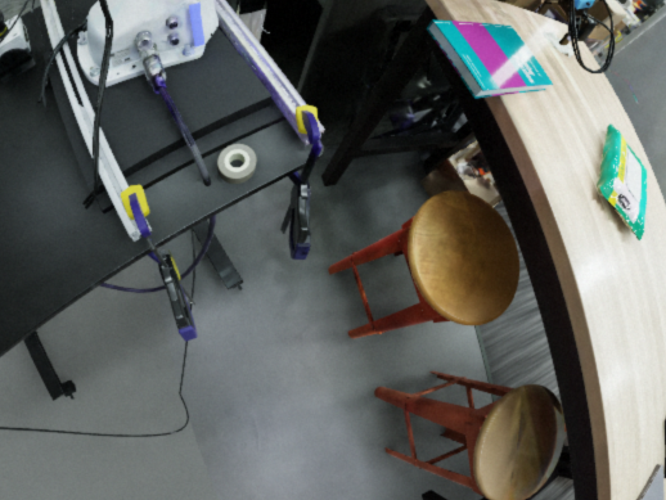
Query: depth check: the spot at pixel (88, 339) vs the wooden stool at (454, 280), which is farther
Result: spot at pixel (88, 339)
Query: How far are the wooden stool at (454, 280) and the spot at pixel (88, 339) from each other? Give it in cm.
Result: 122.8
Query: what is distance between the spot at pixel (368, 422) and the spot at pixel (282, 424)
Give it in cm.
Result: 33.3
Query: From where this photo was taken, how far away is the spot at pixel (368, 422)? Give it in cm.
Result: 125.8
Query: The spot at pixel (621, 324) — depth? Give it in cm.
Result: 48.6
